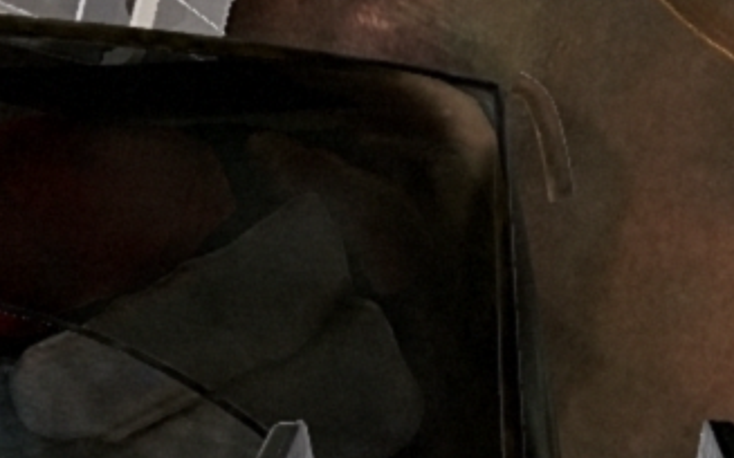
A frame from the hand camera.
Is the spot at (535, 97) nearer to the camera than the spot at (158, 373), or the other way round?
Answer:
Of the spot at (158, 373) and the spot at (535, 97), the camera is closer to the spot at (535, 97).
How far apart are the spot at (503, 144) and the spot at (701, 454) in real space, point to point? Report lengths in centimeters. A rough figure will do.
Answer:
The straight-line distance between the spot at (503, 144) and the spot at (701, 454) is 10cm.
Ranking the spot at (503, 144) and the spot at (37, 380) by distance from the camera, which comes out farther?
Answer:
Of the two, the spot at (503, 144) and the spot at (37, 380), the farther is the spot at (37, 380).
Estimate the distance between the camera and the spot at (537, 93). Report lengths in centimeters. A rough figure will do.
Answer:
Measured from the camera, the spot at (537, 93) is 19cm away.
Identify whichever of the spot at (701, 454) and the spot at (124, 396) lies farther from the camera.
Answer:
Between the spot at (124, 396) and the spot at (701, 454), the one that lies farther from the camera is the spot at (124, 396).
